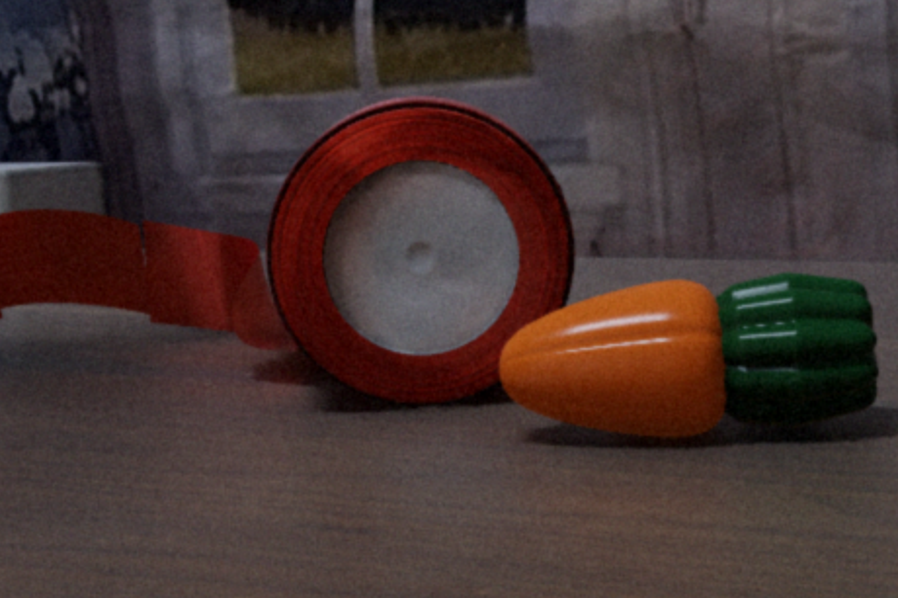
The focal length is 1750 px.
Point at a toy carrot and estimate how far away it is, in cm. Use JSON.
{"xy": [600, 350], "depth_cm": 42.5}
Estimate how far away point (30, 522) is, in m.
0.39
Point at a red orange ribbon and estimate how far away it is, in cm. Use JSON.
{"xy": [377, 260], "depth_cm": 48.1}
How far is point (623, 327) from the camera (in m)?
0.43
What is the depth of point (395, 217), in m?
0.48
